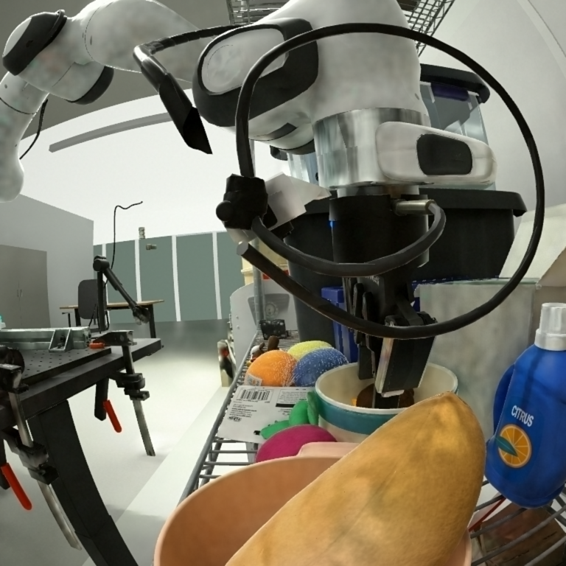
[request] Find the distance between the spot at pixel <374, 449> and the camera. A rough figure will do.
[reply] 0.08 metres
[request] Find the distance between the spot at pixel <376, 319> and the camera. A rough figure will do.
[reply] 0.20 metres
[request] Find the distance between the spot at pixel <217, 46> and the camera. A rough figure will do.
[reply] 0.15 metres
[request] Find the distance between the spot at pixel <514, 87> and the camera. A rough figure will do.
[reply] 0.71 metres
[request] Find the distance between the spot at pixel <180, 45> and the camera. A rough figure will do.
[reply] 0.25 metres
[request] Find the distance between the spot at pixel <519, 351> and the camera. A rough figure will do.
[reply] 0.15 metres
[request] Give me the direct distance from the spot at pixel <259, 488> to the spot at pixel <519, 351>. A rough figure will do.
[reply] 0.19 metres
